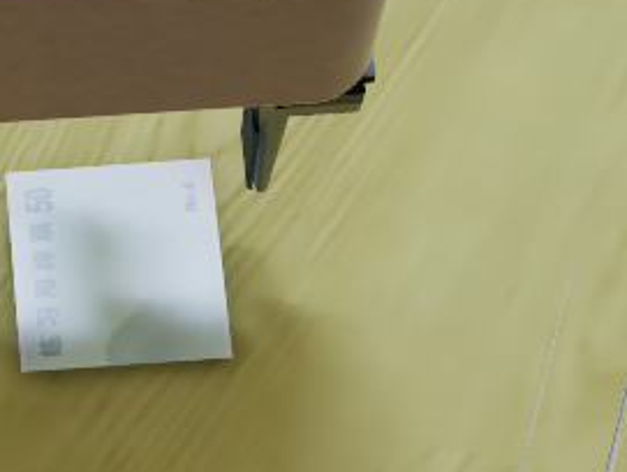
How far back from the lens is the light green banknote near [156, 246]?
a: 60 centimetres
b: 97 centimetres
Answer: b
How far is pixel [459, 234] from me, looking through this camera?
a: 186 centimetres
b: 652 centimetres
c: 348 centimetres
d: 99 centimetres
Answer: d
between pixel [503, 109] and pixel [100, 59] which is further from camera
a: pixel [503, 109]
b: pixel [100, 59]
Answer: a
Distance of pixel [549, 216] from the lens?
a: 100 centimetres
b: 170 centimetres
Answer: a
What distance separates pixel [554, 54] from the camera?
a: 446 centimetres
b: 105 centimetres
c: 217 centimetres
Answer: b
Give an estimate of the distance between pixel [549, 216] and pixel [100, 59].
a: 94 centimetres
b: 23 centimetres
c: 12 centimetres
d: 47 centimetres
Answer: b
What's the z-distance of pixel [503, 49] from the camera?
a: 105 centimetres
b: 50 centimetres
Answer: a
